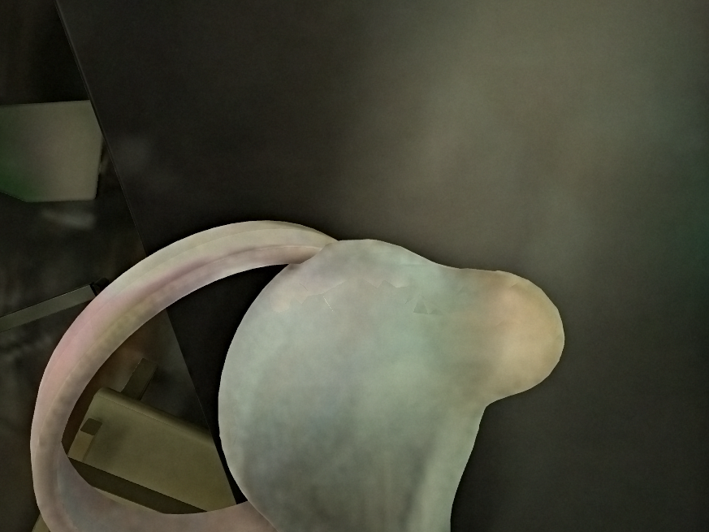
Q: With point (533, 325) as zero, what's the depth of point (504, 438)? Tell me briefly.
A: It's 5.6 cm deeper.
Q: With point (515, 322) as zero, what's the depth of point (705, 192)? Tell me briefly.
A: It's 3.8 cm deeper.
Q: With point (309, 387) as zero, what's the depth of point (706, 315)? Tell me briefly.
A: It's 4.4 cm deeper.
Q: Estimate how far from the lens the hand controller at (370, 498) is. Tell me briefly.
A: Its depth is about 9.2 cm.
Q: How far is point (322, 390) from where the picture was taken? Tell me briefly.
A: 8.7 cm.
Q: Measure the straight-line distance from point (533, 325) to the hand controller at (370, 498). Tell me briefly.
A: Around 4.1 cm.
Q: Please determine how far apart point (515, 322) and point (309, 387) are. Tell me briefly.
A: That's roughly 3.5 cm.
